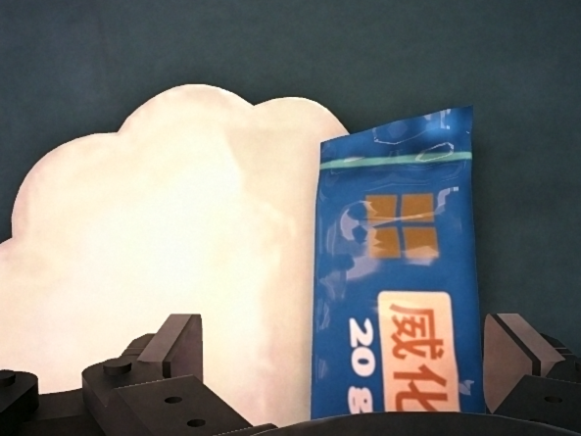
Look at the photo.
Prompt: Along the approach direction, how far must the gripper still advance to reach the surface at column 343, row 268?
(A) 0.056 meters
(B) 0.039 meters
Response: (A)

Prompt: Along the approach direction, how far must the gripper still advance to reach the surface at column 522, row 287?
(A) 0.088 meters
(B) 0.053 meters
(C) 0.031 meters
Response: (A)

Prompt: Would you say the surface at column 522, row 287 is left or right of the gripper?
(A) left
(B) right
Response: (B)

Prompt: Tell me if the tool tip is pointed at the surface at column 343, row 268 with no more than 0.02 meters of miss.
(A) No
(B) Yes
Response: (B)

